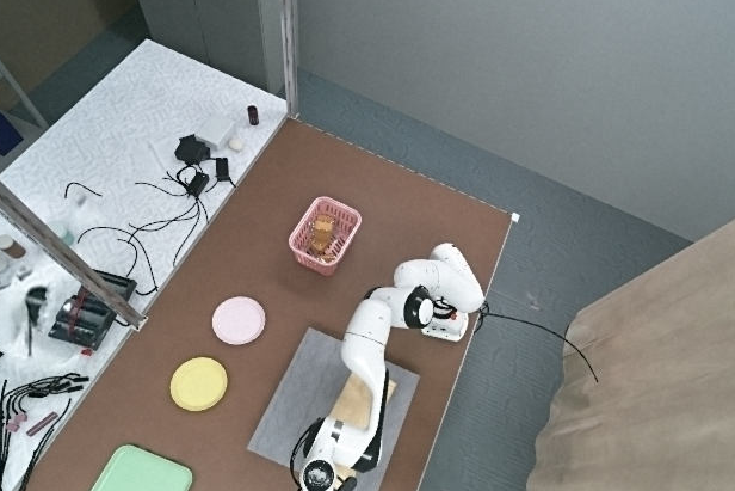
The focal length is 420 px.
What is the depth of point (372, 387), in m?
1.034
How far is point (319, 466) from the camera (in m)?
0.926
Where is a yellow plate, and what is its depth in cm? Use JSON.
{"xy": [203, 387], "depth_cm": 147.5}
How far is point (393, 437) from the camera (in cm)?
141.0
